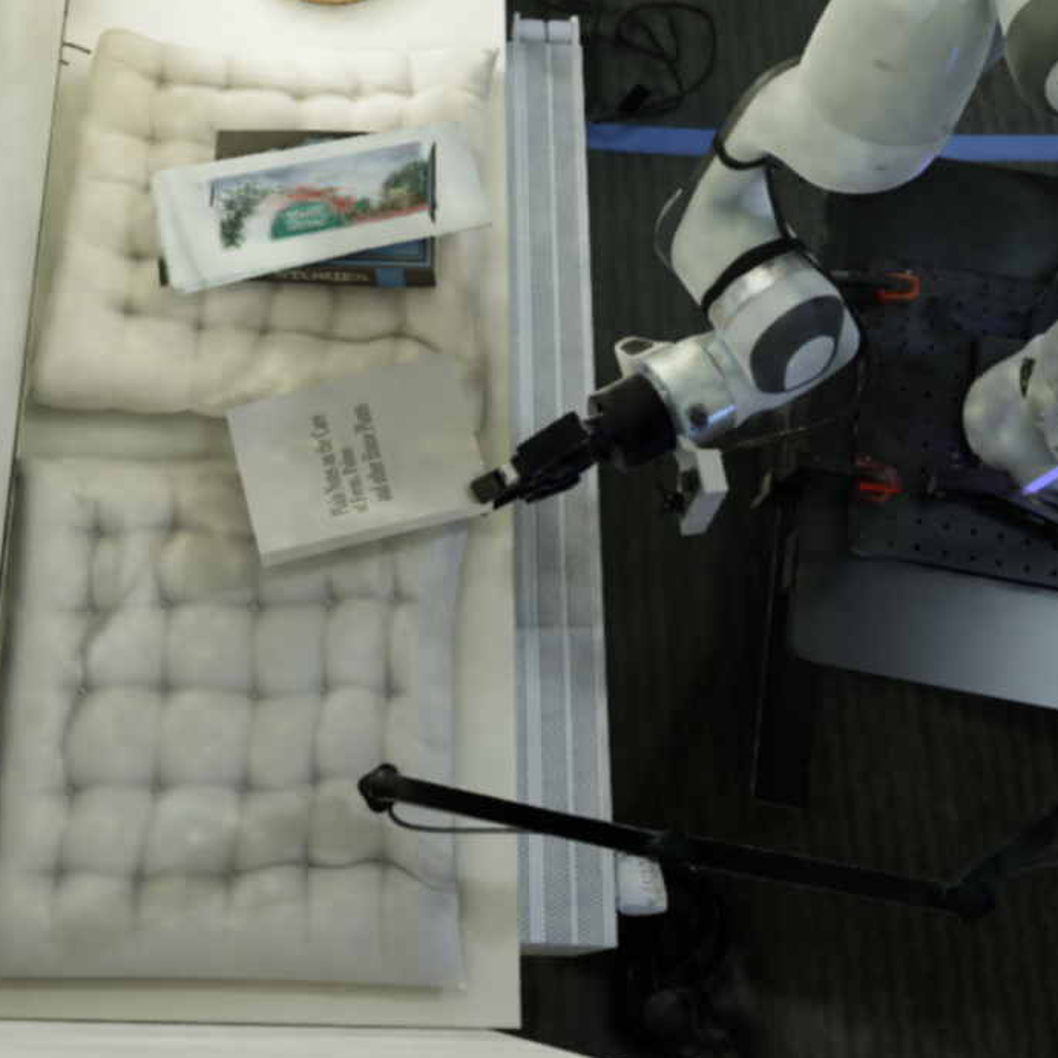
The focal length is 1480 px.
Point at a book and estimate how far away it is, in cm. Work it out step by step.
Location: (321, 460)
Endpoints: (243, 487), (473, 429)
Span in pixels = sqrt((473 - 243)^2 + (487 - 429)^2) = 237 px
Physical span: about 20.3 cm
Distance from the camera = focal length * physical span / span in pixels = 1480 * 20.3 / 237 = 126.8 cm
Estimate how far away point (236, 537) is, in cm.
132.7
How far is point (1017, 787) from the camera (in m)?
2.014
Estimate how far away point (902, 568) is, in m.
1.364
